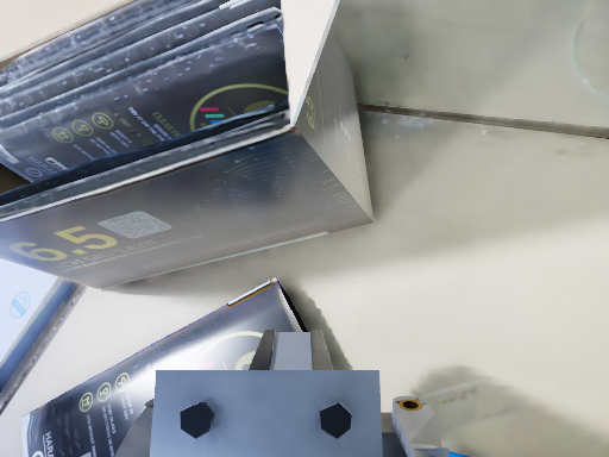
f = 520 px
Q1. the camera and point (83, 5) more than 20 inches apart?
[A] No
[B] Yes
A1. A

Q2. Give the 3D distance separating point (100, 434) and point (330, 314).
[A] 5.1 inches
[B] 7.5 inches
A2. A

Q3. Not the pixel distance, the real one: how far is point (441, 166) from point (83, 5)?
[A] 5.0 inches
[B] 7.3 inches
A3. B

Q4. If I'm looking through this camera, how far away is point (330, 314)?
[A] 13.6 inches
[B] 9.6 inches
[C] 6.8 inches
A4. B

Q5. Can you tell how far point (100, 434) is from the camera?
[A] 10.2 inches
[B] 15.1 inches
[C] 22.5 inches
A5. A

